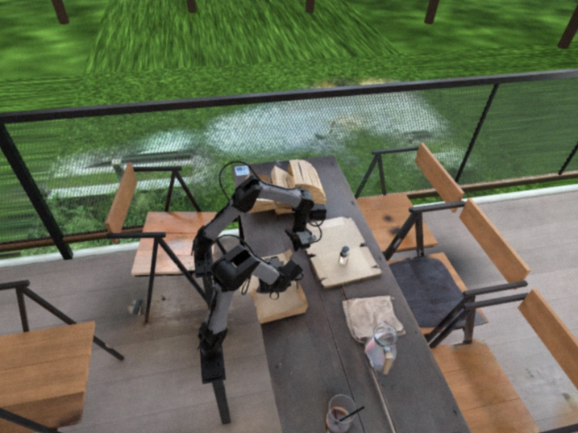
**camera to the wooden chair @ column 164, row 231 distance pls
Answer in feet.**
7.2

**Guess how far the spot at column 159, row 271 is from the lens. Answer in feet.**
6.5

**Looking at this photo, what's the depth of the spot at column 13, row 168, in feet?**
6.6

